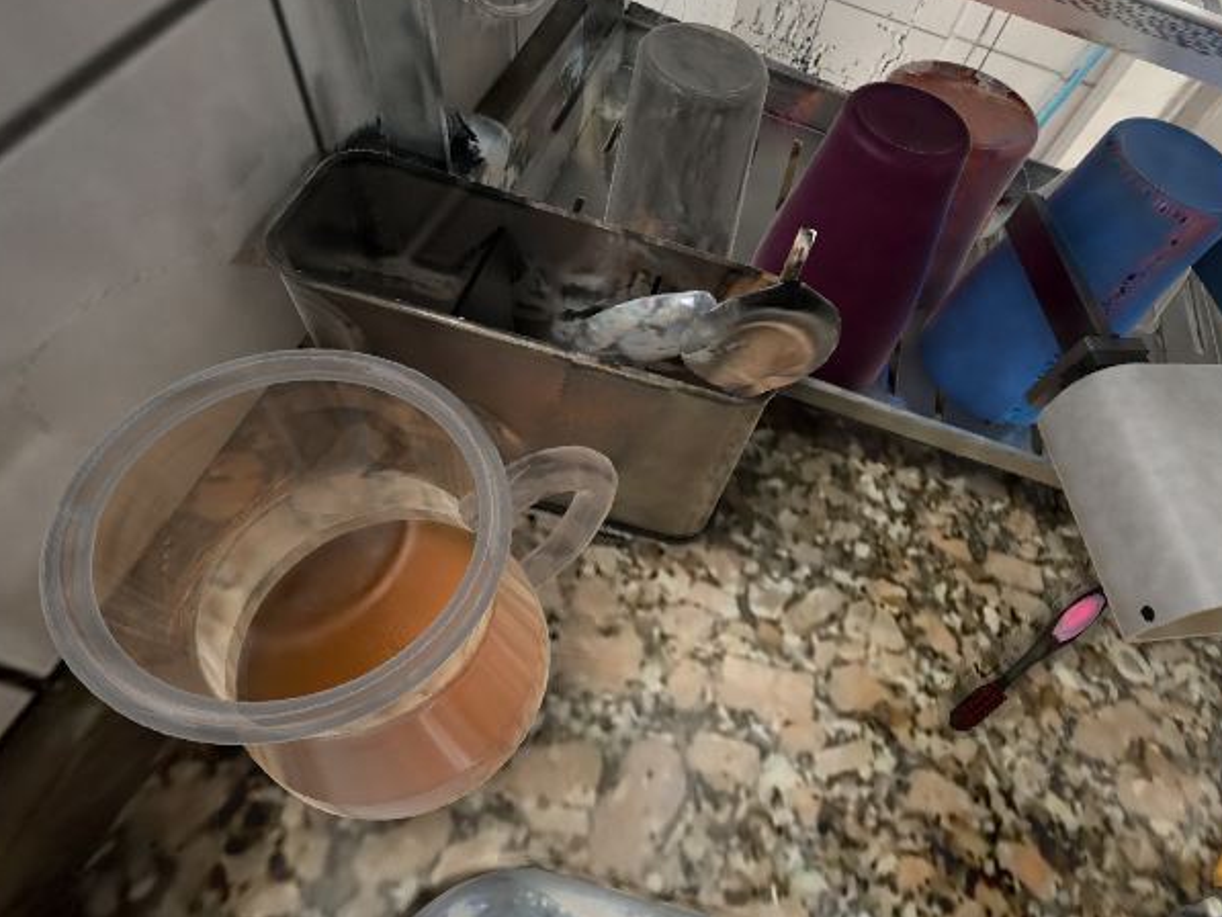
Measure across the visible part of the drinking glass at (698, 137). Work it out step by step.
True size ≈ 6.0 cm
Edge pixels: (624, 121), (753, 149)
Size in the image = √((753 - 624)² + (149 - 121)²) = 132 px
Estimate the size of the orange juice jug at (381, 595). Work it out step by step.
True size ≈ 14.3 cm
Edge pixels: (82, 462), (548, 670)
Size in the image = √((548 - 82)² + (670 - 462)²) = 510 px
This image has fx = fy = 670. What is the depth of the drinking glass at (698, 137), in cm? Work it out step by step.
Distance = focal length · true size / size in the image = 670 · 6.0 / 132 = 30.5 cm
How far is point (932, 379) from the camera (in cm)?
38.9
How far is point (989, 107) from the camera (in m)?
0.353
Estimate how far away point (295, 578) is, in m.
0.239
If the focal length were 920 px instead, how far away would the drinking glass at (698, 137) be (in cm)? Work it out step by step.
Distance = focal length · true size / size in the image = 920 · 6.0 / 132 = 41.8 cm
